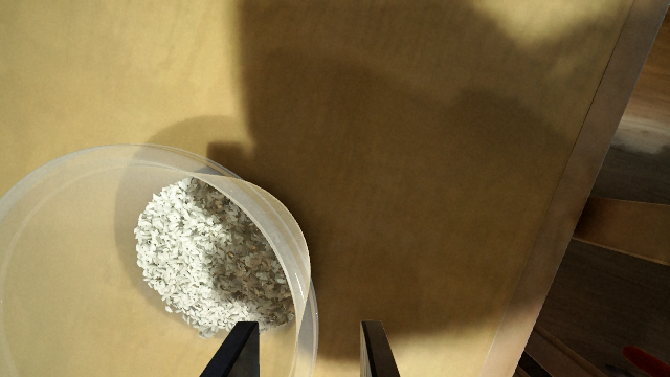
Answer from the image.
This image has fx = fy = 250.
Query: If I'm looking through this camera, how far away is the spot at column 196, row 20? Reply in plain English.
Result: 164mm.
Query: Let me know the depth of the white flakes at column 153, row 237. Reply in plain English.
Result: Roughly 157mm.
Query: I want to know how far the spot at column 648, row 228 is from the camera. Reply in plain English.
Result: It's roughly 136mm from the lens.
